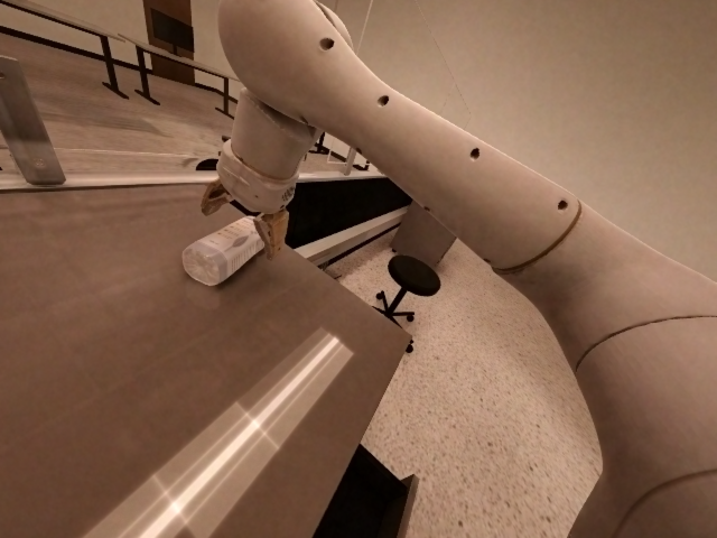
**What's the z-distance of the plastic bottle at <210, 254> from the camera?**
316mm

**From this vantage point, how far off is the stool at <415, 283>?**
1216mm

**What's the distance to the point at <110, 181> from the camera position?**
444mm

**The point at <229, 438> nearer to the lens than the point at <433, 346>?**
Yep

